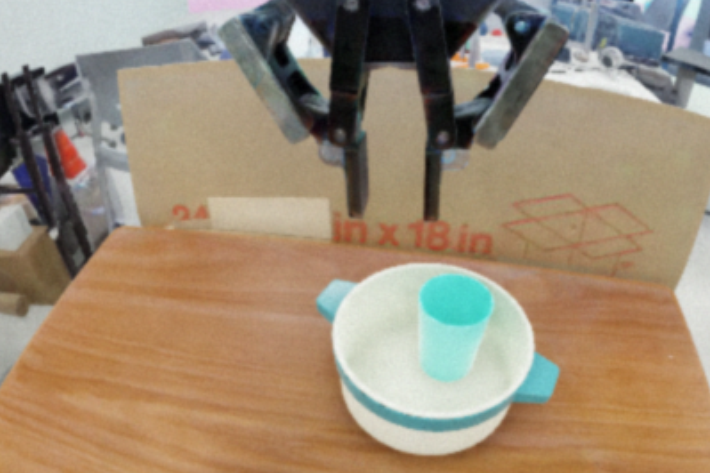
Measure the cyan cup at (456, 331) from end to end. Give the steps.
True size ~ 7.3 cm
Endpoints: (456, 273), (456, 380)
Size in pixels = 380 - 273 = 107 px
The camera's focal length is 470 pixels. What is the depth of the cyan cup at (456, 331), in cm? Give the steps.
Distance from the camera = focal length * true size / size in pixels = 470 * 7.3 / 107 = 32.1 cm
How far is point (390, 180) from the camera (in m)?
0.421
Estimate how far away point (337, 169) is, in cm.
41.9
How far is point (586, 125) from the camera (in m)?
0.375
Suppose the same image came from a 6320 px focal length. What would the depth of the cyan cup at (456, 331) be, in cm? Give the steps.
Distance from the camera = focal length * true size / size in pixels = 6320 * 7.3 / 107 = 431.2 cm
